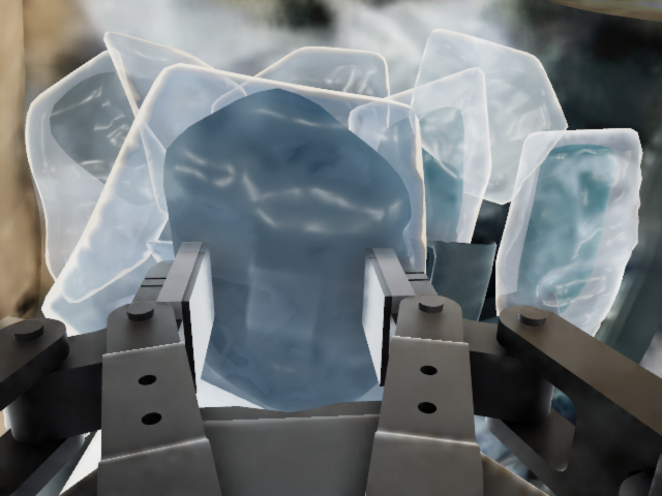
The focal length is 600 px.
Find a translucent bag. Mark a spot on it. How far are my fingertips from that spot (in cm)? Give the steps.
Where the fingertips would meet: pixel (286, 282), depth ≈ 15.4 cm
Translucent bag: pixel (549, 259), depth ≈ 24.5 cm
Forward = object depth − fingertip depth = 24.5 − 15.4 = 9.1 cm
Right of the fingertips ≈ 10.1 cm
Down from the fingertips ≈ -0.4 cm
Straight-line distance = √(forward² + right² + down²) = √(9.1² + 10.1² + (-0.4)²) = 13.6 cm
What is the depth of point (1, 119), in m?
0.228
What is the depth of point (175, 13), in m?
0.242
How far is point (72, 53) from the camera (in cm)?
23.4
